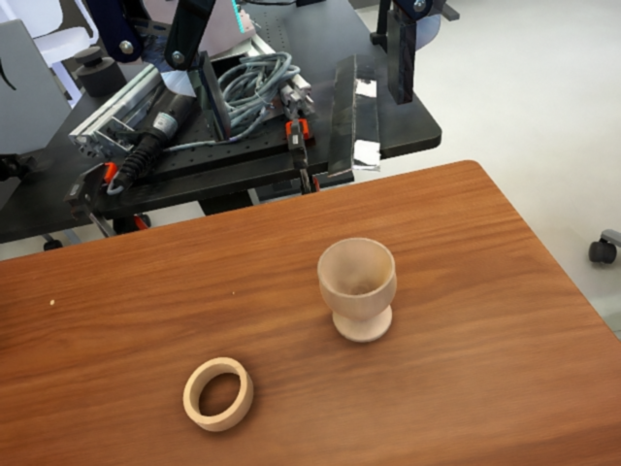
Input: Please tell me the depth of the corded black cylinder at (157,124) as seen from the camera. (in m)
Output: From the lens, the corded black cylinder at (157,124) is about 0.503 metres away.
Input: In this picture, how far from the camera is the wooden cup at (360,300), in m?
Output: The wooden cup at (360,300) sits 0.207 metres from the camera.
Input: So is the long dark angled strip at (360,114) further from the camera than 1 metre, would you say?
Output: no
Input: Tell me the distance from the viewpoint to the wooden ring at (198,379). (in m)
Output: Judging by eye, the wooden ring at (198,379) is 0.238 metres from the camera.
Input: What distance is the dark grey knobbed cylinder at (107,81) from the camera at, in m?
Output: Relative to the camera, the dark grey knobbed cylinder at (107,81) sits at a depth of 0.723 metres.
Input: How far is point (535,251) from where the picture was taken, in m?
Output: The image puts point (535,251) at a depth of 0.275 metres.
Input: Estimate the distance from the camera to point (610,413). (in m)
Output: The depth of point (610,413) is 0.197 metres.
